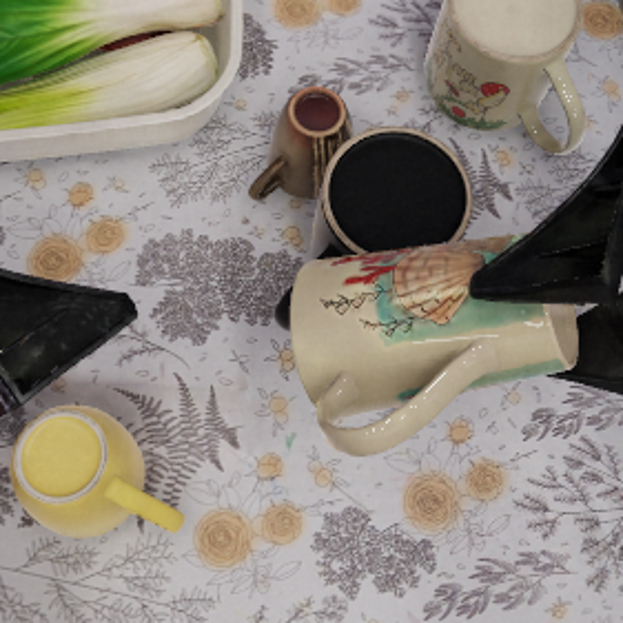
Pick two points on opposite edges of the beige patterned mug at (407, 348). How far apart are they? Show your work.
Physical span ~ 15.5 cm
Edges: (297, 363), (576, 326)
Span in pixels = sqrt((576 - 297)**2 + (363 - 326)**2) = 281 px
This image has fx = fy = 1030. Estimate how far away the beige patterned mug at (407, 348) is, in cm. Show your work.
Depth = focal length * physical span / span in pixels = 1030 * 15.5 / 281 = 56.8 cm
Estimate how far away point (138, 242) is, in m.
0.779
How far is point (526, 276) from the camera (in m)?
0.513
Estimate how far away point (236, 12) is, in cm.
76.5
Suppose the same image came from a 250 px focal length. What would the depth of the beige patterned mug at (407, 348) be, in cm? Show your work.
Depth = focal length * physical span / span in pixels = 250 * 15.5 / 281 = 13.8 cm
